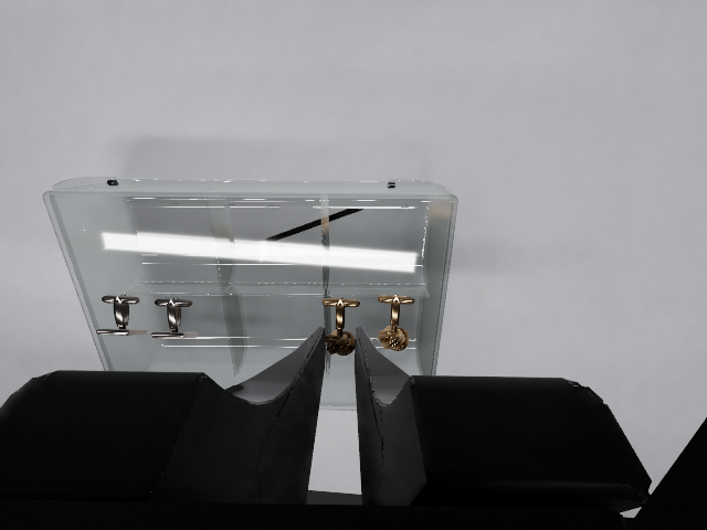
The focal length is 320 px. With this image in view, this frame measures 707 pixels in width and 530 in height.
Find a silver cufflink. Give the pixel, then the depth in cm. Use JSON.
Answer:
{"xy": [175, 317], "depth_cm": 14.7}

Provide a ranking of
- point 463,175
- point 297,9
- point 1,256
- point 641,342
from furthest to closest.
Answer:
point 641,342, point 1,256, point 463,175, point 297,9

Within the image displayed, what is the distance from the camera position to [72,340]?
223 mm

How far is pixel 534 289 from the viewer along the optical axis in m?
0.206

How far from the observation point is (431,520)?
24mm

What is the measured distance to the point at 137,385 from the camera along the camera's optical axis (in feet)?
0.107

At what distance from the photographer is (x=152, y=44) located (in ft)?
0.513

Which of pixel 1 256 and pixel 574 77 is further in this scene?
pixel 1 256

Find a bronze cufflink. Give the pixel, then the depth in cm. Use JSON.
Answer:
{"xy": [333, 341], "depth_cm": 14.2}

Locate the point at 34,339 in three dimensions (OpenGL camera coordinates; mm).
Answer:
(-225, -53, -223)

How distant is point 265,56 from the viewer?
158 mm

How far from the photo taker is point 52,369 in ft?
0.764

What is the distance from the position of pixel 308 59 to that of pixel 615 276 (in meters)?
0.225

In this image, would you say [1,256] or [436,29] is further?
[1,256]

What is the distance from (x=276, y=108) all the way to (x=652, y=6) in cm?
18.7

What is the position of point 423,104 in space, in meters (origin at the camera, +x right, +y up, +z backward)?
(0.037, 0.084, -0.166)

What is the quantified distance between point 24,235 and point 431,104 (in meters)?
0.253

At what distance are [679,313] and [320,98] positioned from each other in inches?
10.58

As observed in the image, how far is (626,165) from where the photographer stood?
0.579ft
